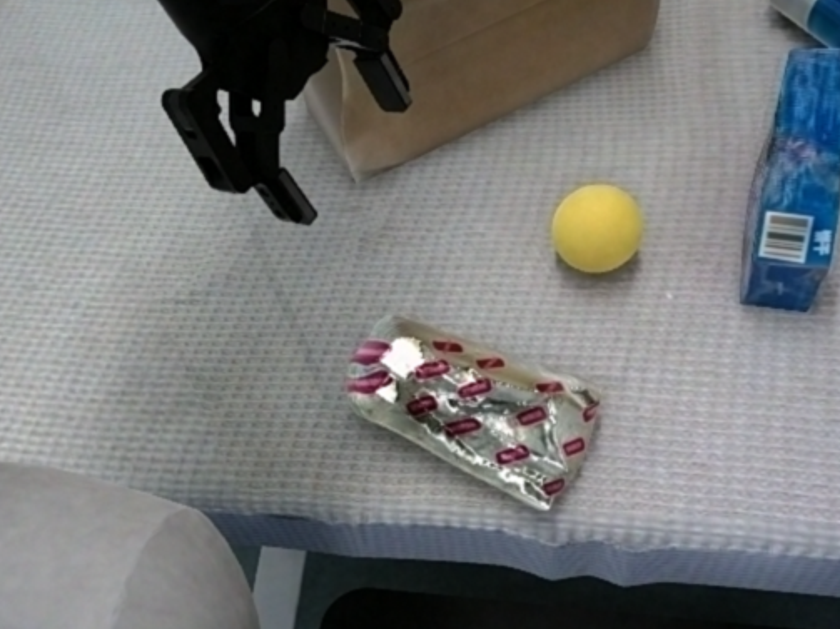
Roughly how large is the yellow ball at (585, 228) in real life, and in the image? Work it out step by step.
True size ~ 6.1 cm
Edge pixels: (553, 228), (642, 228)
Apparent size = 642 - 553 = 89 px
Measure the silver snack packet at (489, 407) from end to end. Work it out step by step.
True size ~ 16.0 cm
Edge pixels: (364, 345), (584, 455)
Apparent size = sqrt((584 - 364)**2 + (455 - 345)**2) = 246 px
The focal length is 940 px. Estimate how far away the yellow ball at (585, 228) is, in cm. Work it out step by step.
Depth = focal length * true size / apparent size = 940 * 6.1 / 89 = 64.4 cm
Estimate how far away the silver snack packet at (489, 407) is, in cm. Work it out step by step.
Depth = focal length * true size / apparent size = 940 * 16.0 / 246 = 61.1 cm
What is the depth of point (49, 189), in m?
0.859
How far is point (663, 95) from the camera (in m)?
0.774
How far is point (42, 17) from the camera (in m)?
1.001
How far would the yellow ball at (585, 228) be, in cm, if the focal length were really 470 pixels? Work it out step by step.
Depth = focal length * true size / apparent size = 470 * 6.1 / 89 = 32.2 cm
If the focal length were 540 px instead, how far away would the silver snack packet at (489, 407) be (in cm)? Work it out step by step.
Depth = focal length * true size / apparent size = 540 * 16.0 / 246 = 35.1 cm
